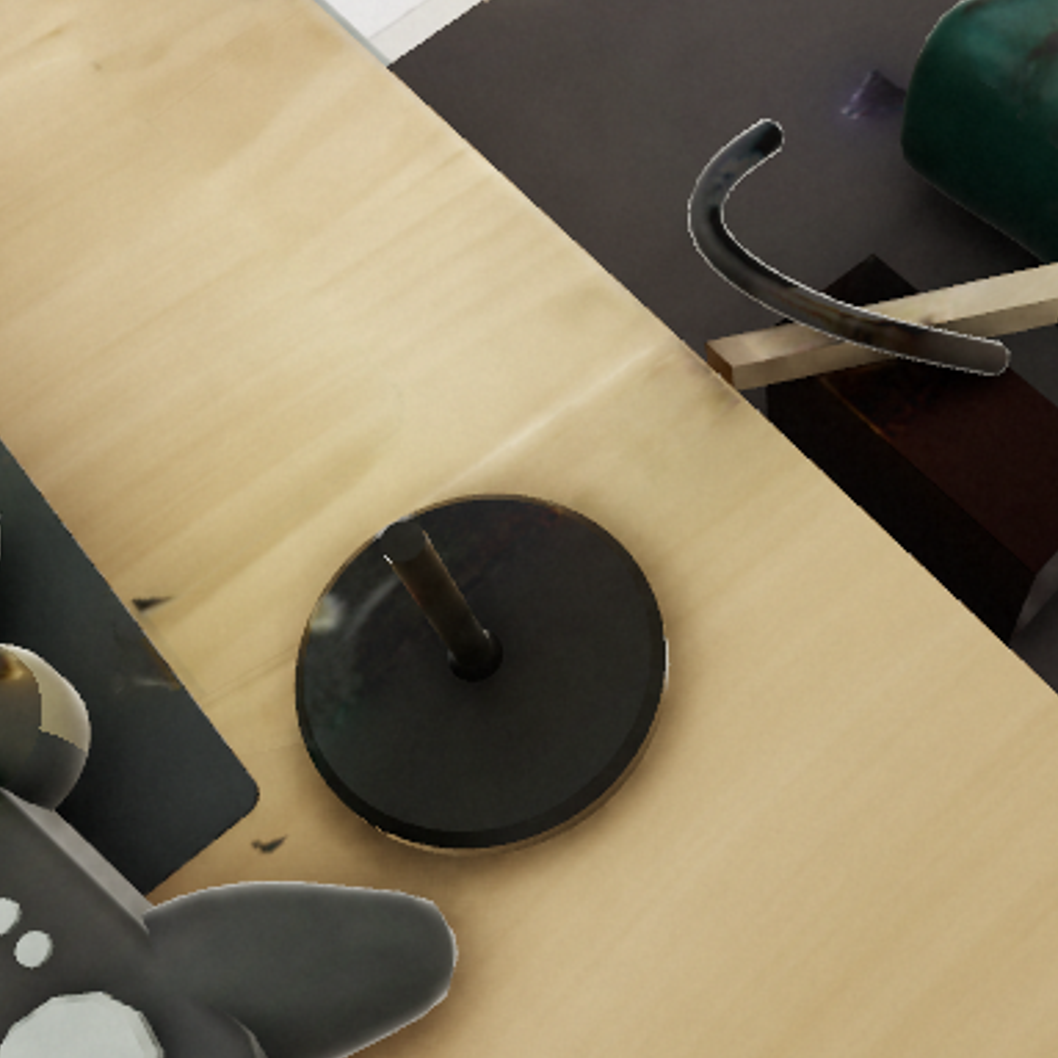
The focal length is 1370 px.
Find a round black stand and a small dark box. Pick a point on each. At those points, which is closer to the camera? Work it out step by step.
Round black stand: at (407, 656), depth ≈ 29.3 cm
Small dark box: at (951, 457), depth ≈ 35.5 cm
Comparison: 29.3 < 35.5
Closer to the camera: round black stand
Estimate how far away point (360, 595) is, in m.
0.30
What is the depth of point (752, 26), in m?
0.49
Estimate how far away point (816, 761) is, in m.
0.29
